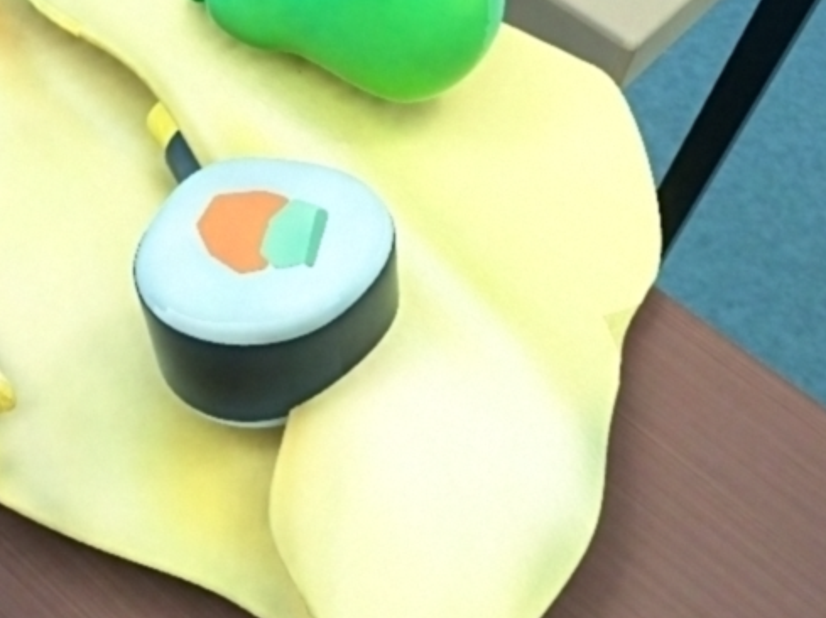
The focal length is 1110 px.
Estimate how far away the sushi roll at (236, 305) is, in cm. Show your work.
True size ≈ 4.0 cm
Opposite edges: (163, 379), (363, 180)
Apparent size = √((363 − 163)² + (379 − 180)²) = 282 px
Distance from the camera = focal length × true size / apparent size = 1110 × 4.0 / 282 = 15.7 cm
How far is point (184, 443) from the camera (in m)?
0.168
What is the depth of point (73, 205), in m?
0.188
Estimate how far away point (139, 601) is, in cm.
16.4
